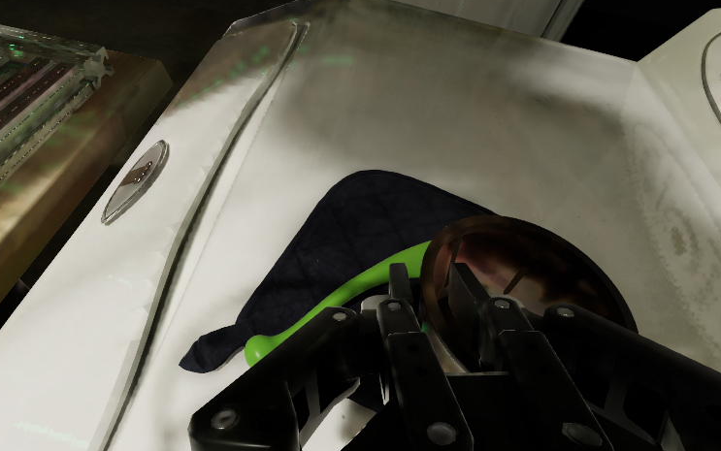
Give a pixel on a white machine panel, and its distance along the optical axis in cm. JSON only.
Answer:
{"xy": [115, 255], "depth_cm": 25.4}

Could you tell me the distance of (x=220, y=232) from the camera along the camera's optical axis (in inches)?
9.26

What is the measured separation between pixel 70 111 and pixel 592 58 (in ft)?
2.00

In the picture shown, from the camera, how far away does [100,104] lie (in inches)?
15.64

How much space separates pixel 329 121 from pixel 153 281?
17.7 cm

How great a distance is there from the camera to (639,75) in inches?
19.16

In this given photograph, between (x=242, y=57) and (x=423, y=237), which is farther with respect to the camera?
(x=242, y=57)

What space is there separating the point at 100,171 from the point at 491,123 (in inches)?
15.19

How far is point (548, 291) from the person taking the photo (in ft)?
0.64

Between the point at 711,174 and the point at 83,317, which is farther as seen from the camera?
the point at 711,174

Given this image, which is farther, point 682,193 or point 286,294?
point 682,193

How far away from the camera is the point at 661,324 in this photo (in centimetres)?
24.6

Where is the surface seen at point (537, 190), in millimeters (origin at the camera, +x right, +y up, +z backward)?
(144, 28, -307)

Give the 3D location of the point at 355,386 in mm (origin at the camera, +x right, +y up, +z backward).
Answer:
(-2, -53, -125)

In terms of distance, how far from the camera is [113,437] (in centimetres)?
17.7

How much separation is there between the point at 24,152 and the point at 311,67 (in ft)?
0.86

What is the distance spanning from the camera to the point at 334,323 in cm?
11.7

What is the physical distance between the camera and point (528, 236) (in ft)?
0.61
